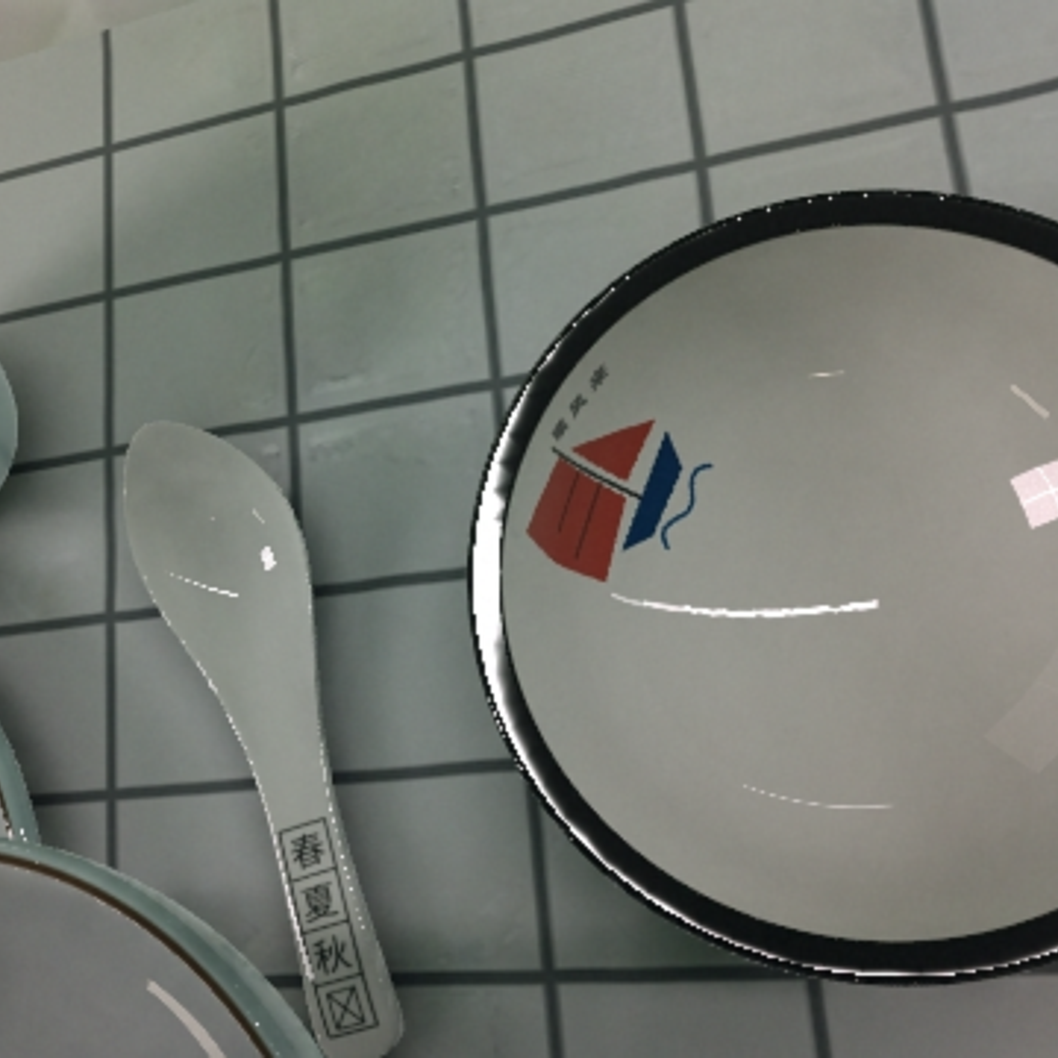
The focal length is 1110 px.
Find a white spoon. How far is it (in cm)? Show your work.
Location: (195, 559)
Opposite edges: (170, 420), (402, 1031)
Span in pixels = sqrt((402 - 170)**2 + (1031 - 420)**2) = 654 px
Actual span ~ 12.7 cm
Depth = focal length * actual span / span in pixels = 1110 * 12.7 / 654 = 21.6 cm
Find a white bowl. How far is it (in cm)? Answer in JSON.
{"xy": [883, 639], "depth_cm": 19.5}
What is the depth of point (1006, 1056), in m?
0.183
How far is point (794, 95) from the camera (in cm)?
22.6
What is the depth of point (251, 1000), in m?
0.129
